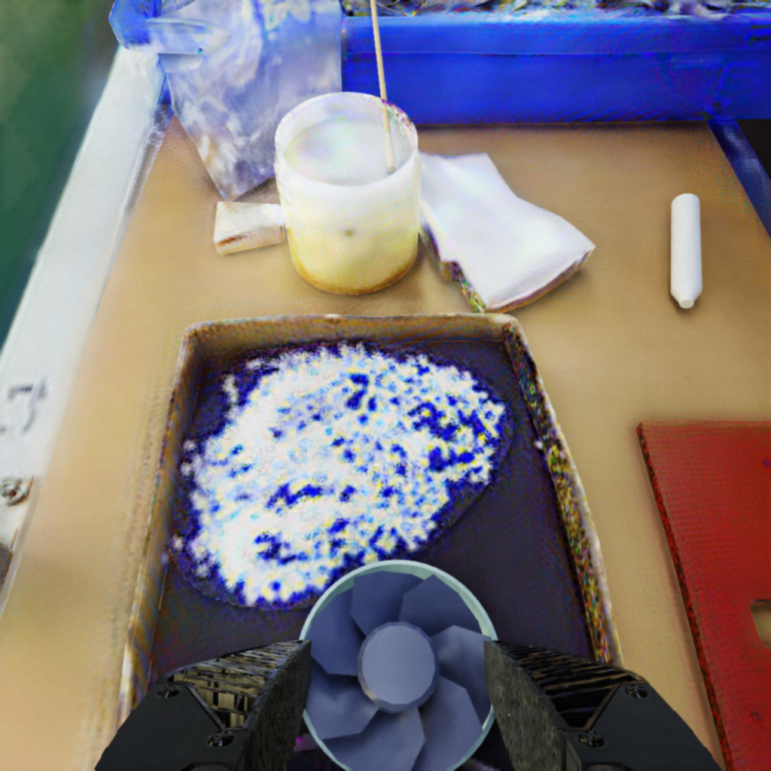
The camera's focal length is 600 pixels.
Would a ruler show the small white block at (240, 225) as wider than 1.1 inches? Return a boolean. true
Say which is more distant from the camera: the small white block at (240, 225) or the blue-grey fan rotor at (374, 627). the small white block
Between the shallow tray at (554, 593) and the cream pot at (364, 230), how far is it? 18.0 centimeters
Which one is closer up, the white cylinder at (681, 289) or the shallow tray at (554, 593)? the shallow tray
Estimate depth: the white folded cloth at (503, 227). 31.9 centimeters
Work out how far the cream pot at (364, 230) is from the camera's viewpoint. 28.7 centimeters
